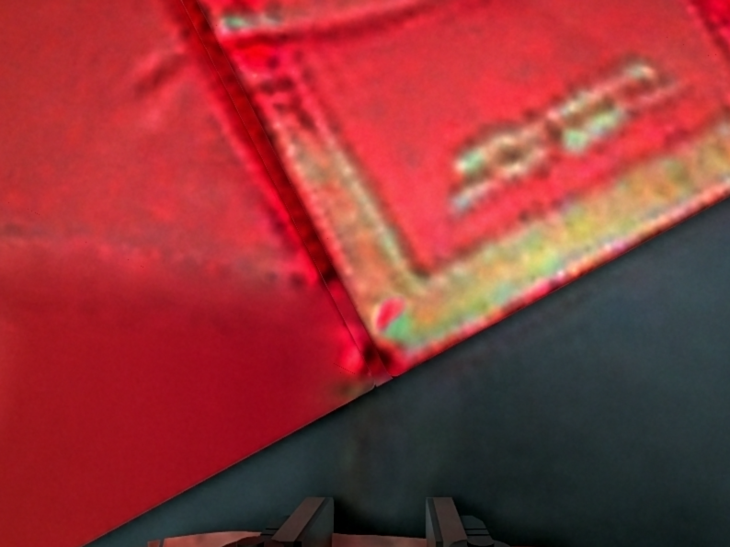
To bring the jaws onto the spot at x=387, y=434 vertically in the wrist view, the gripper should travel 26 millimeters up.
The side-to-side move that centers the gripper on the spot at x=541, y=507 is 45 millimeters right.
The spot at x=698, y=489 lies to the gripper's right.
